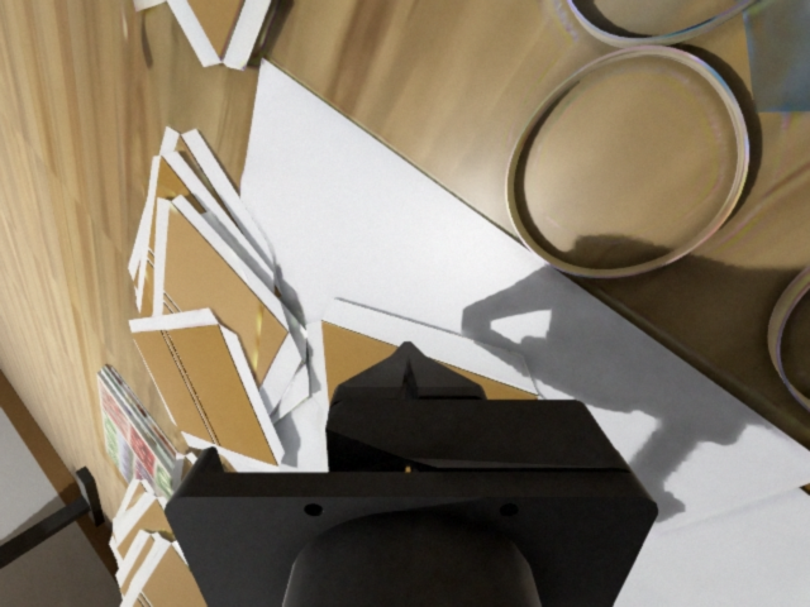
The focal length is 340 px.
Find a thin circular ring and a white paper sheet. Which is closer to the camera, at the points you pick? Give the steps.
Thin circular ring: at (605, 61), depth ≈ 12.1 cm
White paper sheet: at (330, 240), depth ≈ 22.9 cm
Depths: 12.1 < 22.9
Answer: thin circular ring
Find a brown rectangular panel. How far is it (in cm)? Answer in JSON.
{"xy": [180, 228], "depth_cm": 29.8}
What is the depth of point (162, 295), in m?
0.37
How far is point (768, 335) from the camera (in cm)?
12.7
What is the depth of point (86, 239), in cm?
48.8
